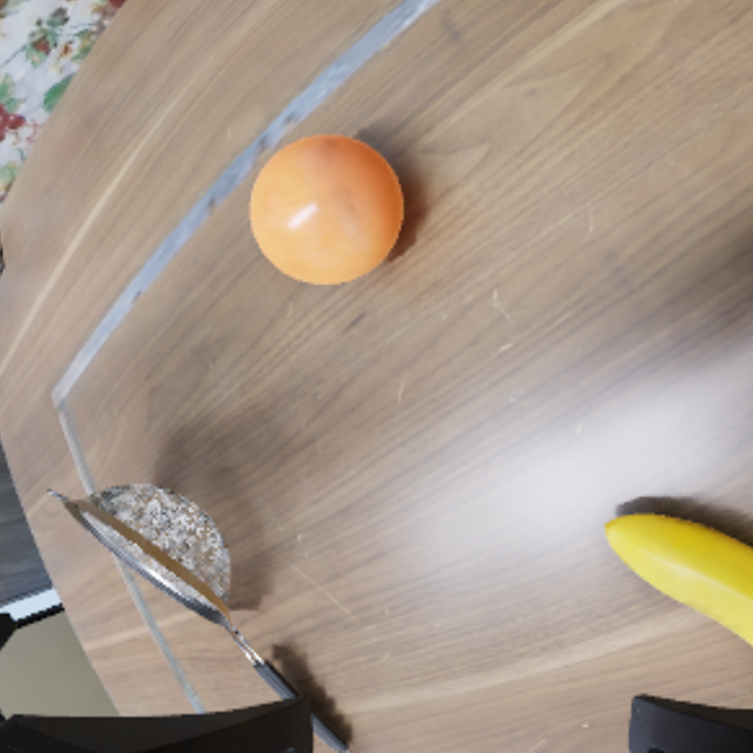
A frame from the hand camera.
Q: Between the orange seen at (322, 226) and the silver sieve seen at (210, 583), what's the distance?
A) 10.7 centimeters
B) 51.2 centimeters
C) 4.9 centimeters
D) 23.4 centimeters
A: D
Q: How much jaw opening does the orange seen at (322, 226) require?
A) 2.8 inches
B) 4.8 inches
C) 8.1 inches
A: A
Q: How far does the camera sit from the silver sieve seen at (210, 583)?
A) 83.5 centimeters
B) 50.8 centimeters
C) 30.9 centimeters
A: C
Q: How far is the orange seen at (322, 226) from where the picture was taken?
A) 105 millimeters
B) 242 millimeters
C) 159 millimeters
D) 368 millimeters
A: B
